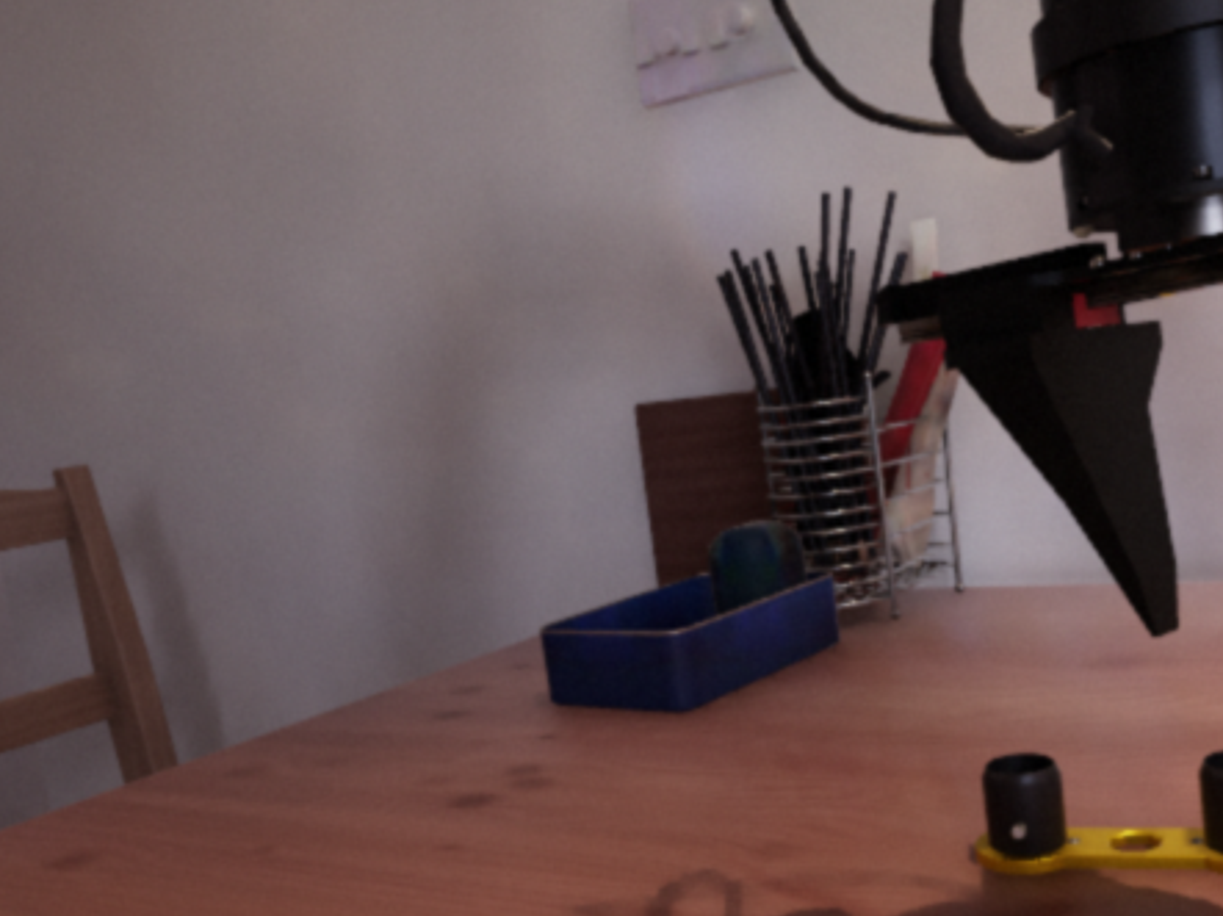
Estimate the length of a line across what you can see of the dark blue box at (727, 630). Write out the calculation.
Physical span: about 19.1 cm
Edges: (547, 691), (835, 595)
Span in the image = sqrt((835 - 547)^2 + (691 - 595)^2) = 304 px
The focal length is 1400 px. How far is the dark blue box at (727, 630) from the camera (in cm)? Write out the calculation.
Distance from the camera = focal length * physical span / span in the image = 1400 * 19.1 / 304 = 88.0 cm
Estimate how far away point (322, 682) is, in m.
1.49
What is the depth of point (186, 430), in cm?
153.5
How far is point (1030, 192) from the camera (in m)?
0.98
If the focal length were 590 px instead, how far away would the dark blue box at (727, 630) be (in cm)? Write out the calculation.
Distance from the camera = focal length * physical span / span in the image = 590 * 19.1 / 304 = 37.1 cm
